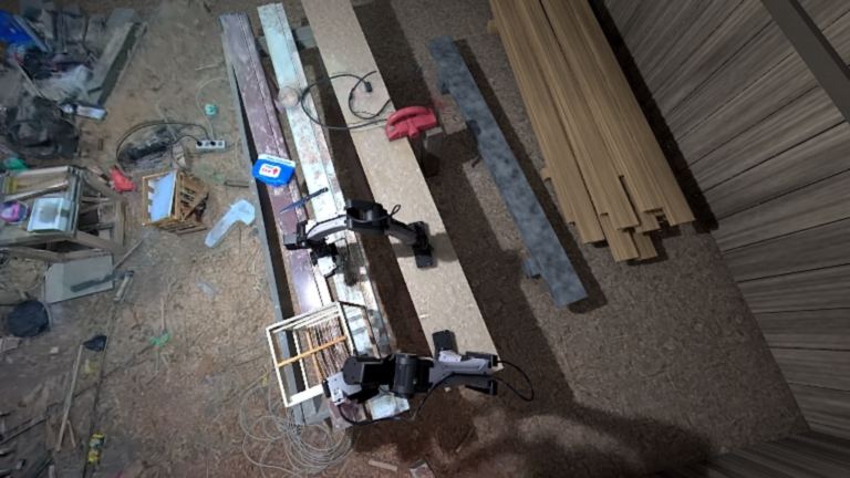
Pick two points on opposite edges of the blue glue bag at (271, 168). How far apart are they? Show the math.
Real size ≈ 18.3 cm
Edges: (255, 161), (291, 177)
Apparent size = √((291 - 255)² + (177 - 161)²) = 39 px
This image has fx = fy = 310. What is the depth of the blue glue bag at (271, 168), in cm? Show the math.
Depth = focal length × real size / apparent size = 310 × 18.3 / 39 = 145.5 cm
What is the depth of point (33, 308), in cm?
172.0
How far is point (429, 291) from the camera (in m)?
1.28
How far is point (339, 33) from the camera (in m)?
1.68
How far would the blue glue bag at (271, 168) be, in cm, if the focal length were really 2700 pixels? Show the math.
Depth = focal length × real size / apparent size = 2700 × 18.3 / 39 = 1266.9 cm
